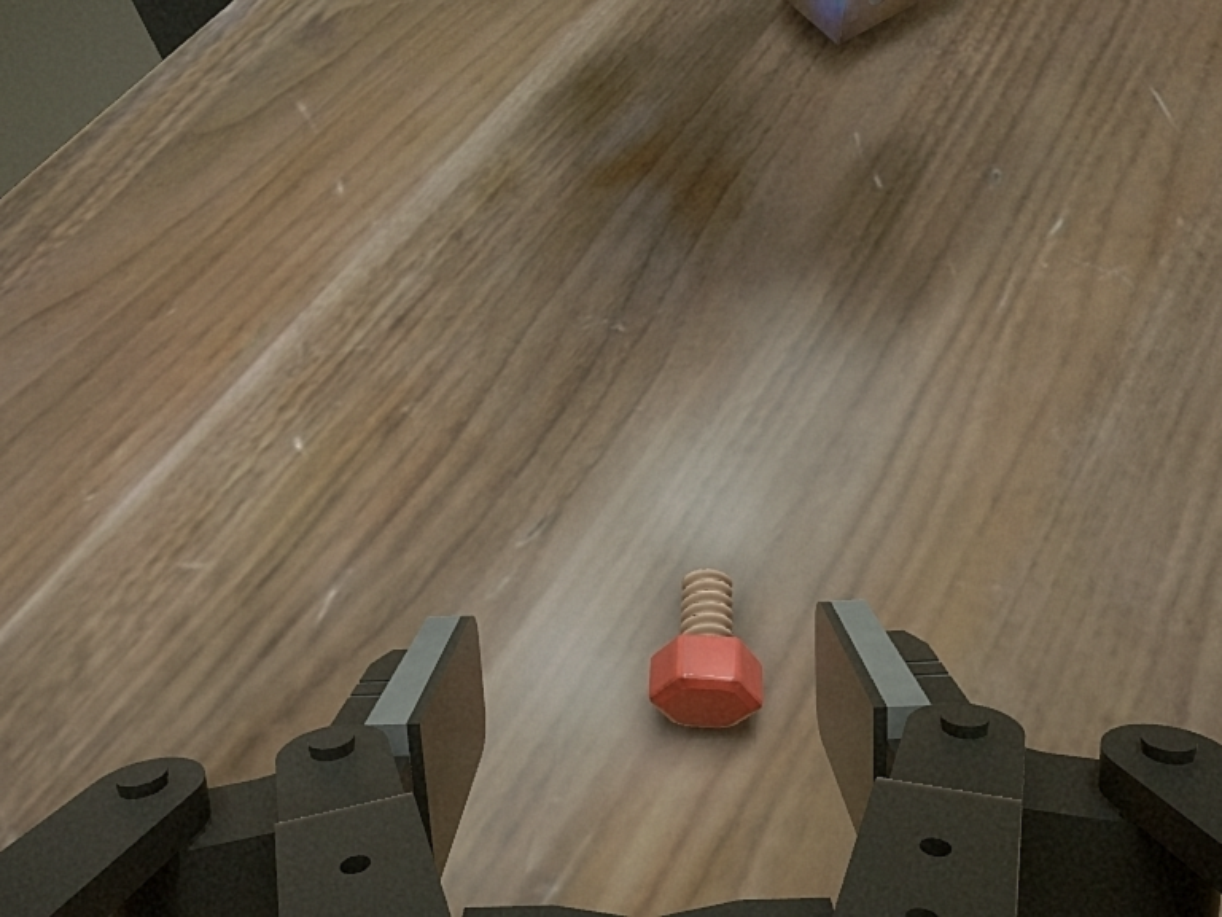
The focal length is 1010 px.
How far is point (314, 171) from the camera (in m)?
0.31
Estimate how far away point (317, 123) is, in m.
0.32
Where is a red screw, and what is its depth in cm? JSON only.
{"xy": [710, 666], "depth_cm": 21.6}
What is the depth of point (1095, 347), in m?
0.28
